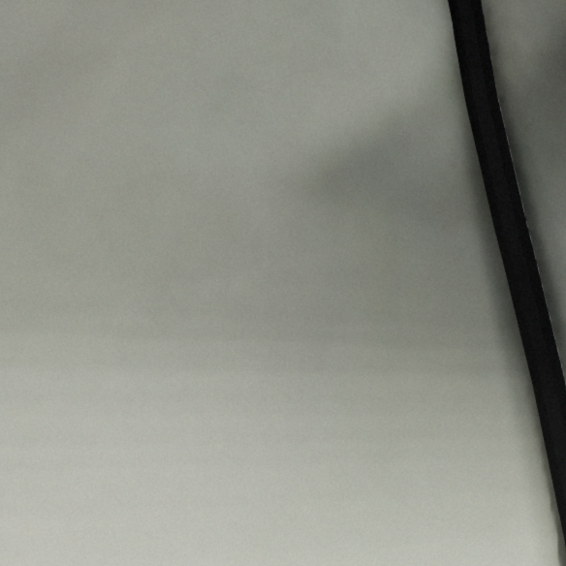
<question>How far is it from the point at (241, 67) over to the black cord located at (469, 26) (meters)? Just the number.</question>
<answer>0.029</answer>
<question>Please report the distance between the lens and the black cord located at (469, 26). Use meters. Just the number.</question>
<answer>0.138</answer>
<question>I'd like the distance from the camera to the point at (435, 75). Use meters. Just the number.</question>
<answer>0.139</answer>
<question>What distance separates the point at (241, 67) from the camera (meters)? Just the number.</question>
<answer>0.133</answer>
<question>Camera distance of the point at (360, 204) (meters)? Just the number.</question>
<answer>0.139</answer>
